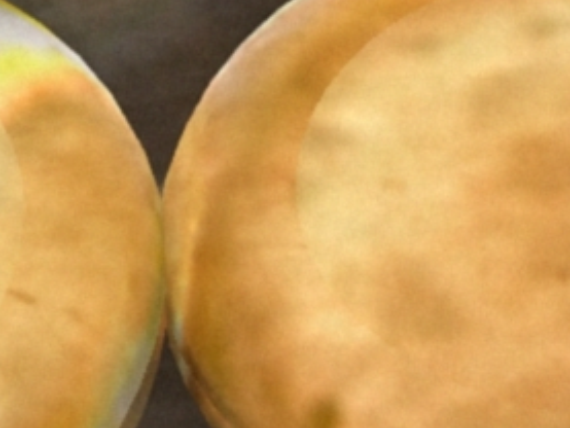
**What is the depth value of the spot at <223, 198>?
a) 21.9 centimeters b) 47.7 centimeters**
b)

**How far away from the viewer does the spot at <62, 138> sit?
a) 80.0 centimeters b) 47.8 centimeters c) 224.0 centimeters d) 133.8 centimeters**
b)

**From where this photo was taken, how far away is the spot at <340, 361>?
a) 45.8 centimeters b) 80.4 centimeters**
a)

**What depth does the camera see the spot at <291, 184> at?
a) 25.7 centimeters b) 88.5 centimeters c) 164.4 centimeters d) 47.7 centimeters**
d)

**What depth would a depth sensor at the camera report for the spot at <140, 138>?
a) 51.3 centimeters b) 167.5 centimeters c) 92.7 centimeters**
a)

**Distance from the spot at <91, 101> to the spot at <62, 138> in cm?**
0.8 centimeters

